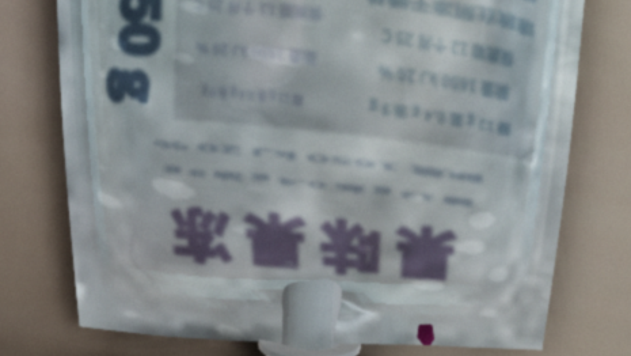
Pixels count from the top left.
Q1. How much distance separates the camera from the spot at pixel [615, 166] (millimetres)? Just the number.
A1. 163

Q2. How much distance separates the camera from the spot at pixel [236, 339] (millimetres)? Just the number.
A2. 163

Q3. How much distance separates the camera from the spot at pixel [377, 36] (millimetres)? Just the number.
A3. 138

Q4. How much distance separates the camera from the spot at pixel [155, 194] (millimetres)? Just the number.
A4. 150

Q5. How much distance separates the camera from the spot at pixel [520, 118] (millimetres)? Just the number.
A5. 149

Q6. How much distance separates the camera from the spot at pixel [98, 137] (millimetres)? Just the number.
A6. 155

